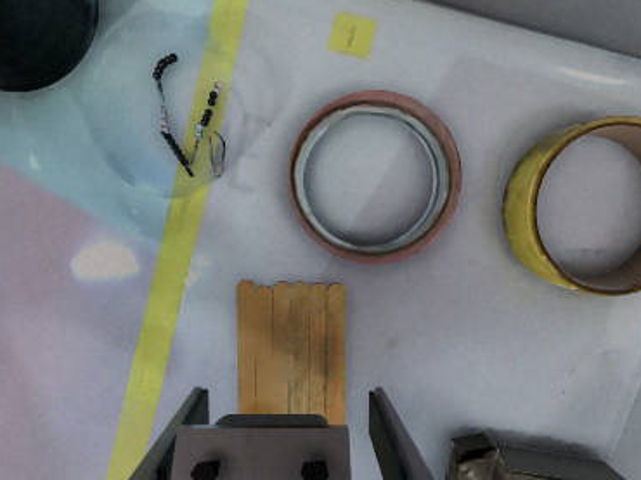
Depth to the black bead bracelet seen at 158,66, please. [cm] 14.6 cm, roughly.
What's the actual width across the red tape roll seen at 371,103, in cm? Just about 8.5 cm.
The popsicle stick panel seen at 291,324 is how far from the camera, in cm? I'd say 15.6 cm.
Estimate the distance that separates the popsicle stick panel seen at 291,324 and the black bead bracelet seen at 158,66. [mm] The distance is about 148 mm.
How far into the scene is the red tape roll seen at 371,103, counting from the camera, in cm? The camera is 13.9 cm from the red tape roll seen at 371,103.
